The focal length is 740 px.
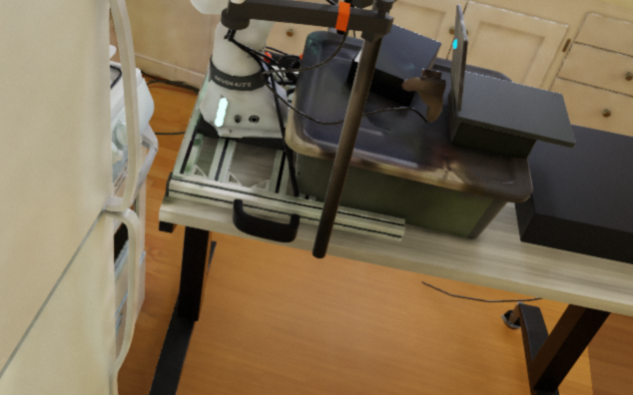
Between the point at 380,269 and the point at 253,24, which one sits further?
the point at 380,269

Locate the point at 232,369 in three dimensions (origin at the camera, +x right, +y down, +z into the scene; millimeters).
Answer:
(-255, 517, 2255)

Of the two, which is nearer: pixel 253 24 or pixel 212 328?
pixel 253 24

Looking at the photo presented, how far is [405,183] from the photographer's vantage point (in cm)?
149.6

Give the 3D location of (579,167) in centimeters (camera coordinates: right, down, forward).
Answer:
(59.8, -7.0, 171.4)

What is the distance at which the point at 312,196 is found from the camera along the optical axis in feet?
5.138

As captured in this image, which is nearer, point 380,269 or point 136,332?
point 136,332

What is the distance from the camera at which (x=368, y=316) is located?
2.501 meters

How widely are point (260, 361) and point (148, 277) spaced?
470 millimetres

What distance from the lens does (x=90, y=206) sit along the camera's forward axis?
99.4cm

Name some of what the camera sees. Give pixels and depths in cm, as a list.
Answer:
- laptop (469, 101): 153.6 cm

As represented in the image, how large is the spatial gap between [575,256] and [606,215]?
0.109m

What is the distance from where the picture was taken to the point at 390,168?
143.3 cm

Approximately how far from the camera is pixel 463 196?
4.931 ft

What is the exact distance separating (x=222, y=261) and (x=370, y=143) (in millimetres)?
1189

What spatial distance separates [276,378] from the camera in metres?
2.264

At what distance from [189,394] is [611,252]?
1226mm

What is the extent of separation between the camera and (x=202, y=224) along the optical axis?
1.521m
